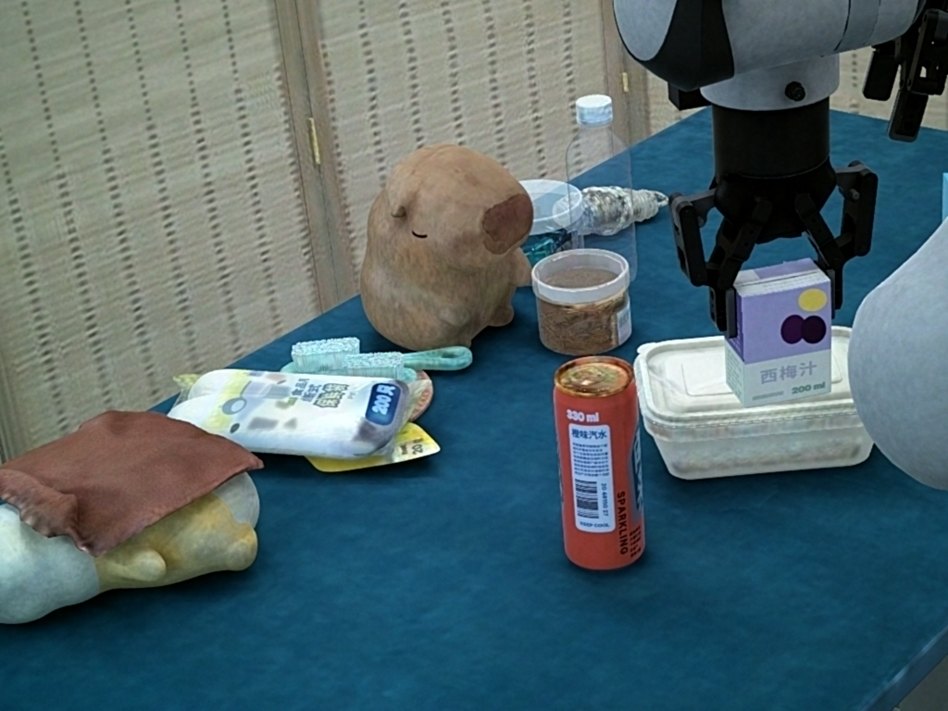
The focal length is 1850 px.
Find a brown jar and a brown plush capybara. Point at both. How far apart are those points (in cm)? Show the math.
Brown jar: pixel (594, 332), depth ≈ 158.1 cm
Brown plush capybara: pixel (463, 278), depth ≈ 158.0 cm
Difference across the image ≈ 12.1 cm
Depth difference = 158.1 − 158.0 = 0.1 cm
Total distance = √(difference across the image² + depth difference²) = √(12.1² + 0.1²) = 12.1 cm
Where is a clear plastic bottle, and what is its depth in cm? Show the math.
Pixel: (590, 151)
Opposite edges: (569, 204), (633, 200)
Size in the image = √((633 − 569)² + (204 − 200)²) = 64 px
True size ≈ 5.7 cm
Depth = focal length × true size ÷ size in the image = 1850 × 5.7 ÷ 64 = 164.8 cm
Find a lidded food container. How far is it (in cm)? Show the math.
Pixel: (689, 457)
Opposite edges: (658, 448), (871, 445)
Size in the image = √((871 − 658)² + (448 − 445)²) = 213 px
True size ≈ 15.8 cm
Depth = focal length × true size ÷ size in the image = 1850 × 15.8 ÷ 213 = 137.2 cm
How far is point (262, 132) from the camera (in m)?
2.198
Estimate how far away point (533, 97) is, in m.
2.436
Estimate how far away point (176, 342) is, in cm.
220.5
